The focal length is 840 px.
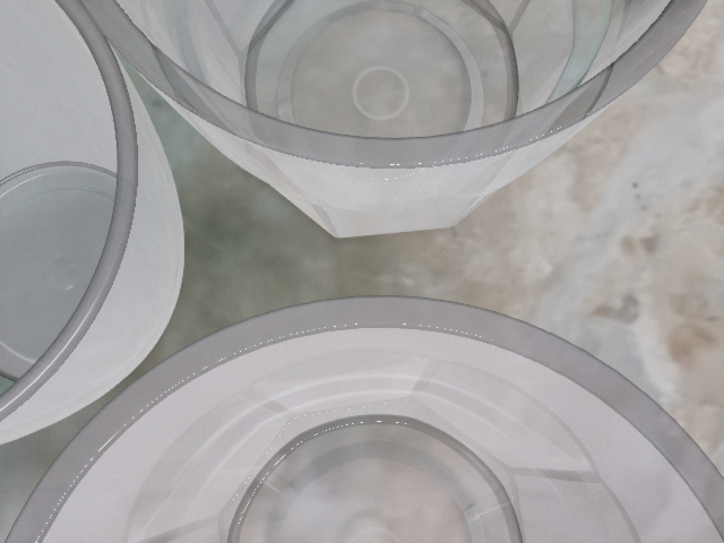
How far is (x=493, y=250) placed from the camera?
0.593 feet

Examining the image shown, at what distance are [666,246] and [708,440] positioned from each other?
0.137ft

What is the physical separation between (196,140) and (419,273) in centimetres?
5.7

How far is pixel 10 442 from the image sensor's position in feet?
0.57

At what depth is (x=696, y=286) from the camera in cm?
17.9

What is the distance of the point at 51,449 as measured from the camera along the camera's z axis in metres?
0.17

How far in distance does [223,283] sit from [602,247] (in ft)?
0.27

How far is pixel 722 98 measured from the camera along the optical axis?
18.6 centimetres

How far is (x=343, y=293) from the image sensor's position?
0.18 m

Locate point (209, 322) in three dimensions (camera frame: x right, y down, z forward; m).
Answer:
(-0.032, 0.011, 0.179)

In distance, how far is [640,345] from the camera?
17.7cm

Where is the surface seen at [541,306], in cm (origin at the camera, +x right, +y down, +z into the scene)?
(3.8, 0.7, 17.9)

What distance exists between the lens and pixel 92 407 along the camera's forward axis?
0.18 metres

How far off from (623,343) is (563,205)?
0.106ft

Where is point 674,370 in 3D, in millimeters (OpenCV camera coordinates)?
(66, 21, 176)

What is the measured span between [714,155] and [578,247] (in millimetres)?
37

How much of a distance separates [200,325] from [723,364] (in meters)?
0.11

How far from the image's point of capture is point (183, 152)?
185mm
